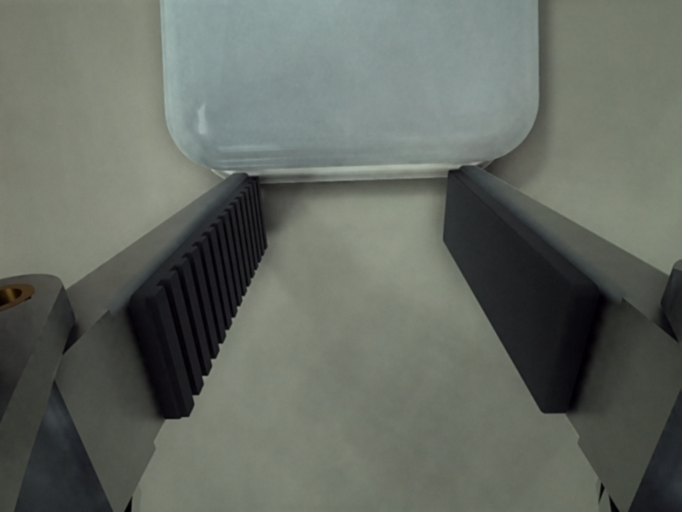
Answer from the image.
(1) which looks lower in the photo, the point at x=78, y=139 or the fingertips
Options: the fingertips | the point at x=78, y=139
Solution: the fingertips
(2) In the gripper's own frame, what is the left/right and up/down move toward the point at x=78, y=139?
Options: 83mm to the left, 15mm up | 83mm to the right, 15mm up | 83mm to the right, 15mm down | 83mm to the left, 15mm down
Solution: 83mm to the left, 15mm up
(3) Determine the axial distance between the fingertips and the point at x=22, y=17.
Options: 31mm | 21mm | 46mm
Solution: 31mm
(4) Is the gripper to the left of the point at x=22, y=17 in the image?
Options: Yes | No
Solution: No
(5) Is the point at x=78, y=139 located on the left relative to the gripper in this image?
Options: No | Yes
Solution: Yes
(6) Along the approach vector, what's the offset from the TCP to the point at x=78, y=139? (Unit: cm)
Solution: 1.5cm
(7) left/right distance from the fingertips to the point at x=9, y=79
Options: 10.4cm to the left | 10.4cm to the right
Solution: 10.4cm to the left
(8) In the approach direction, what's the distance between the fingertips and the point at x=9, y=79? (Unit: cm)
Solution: 2.3cm
